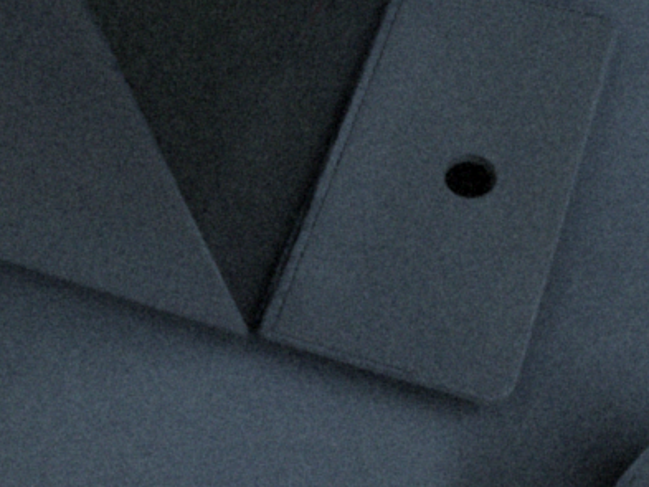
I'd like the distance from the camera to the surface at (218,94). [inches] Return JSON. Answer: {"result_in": 11}
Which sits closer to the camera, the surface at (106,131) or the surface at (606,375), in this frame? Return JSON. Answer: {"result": "surface at (106,131)"}
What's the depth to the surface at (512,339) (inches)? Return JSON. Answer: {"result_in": 14}
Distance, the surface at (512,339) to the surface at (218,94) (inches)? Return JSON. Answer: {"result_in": 6}
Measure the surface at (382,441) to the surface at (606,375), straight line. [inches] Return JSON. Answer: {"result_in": 4}
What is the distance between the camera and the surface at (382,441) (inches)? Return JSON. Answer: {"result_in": 14}
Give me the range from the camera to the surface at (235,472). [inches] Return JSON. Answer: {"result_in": 14}
